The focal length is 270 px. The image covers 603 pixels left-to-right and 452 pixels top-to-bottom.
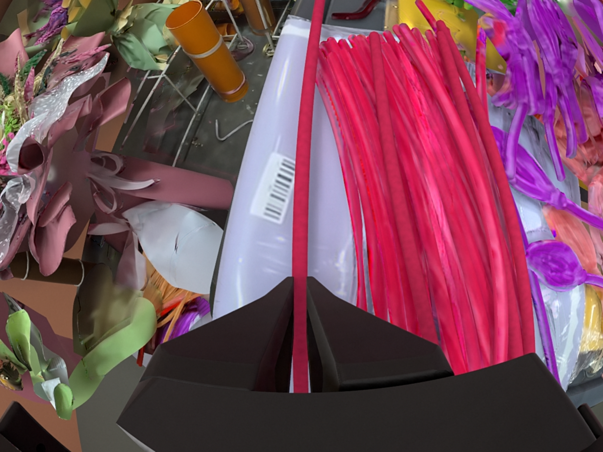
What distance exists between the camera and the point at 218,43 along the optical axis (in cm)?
55.8

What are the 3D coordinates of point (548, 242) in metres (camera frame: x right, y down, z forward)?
(0.160, 0.011, 0.121)

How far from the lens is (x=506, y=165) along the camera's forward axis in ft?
0.441

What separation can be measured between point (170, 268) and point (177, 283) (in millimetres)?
28

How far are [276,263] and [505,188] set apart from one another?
0.441 ft

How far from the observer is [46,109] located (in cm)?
21.4

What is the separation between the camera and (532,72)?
113mm

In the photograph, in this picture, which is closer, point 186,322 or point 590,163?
point 590,163

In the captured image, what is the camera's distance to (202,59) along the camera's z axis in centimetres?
56.9

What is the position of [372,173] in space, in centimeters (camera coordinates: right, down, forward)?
(3.7, -2.8, 13.4)

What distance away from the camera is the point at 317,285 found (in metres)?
0.090

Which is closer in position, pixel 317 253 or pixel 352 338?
pixel 352 338

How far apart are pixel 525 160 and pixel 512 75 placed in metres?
0.061

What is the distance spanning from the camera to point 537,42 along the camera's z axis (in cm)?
10.1

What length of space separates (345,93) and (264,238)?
0.097 metres

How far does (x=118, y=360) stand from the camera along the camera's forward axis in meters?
0.347

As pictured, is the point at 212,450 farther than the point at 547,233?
No
